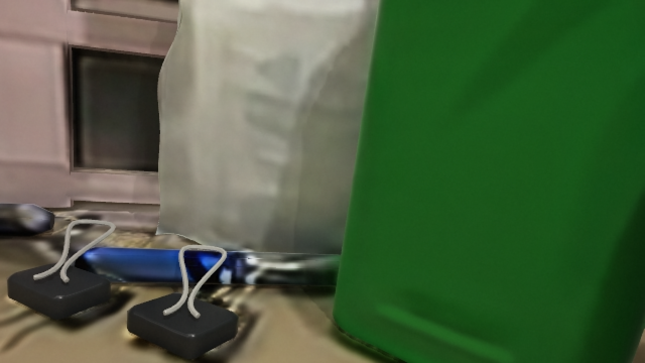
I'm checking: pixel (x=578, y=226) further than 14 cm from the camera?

no

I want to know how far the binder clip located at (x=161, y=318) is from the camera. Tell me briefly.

11.4 cm, roughly.

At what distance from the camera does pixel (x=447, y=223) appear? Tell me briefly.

Roughly 10.7 cm from the viewpoint.

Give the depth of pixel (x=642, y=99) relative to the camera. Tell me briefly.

The depth is 8.4 cm.

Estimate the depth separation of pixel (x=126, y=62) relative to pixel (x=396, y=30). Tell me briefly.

About 6.8 cm.

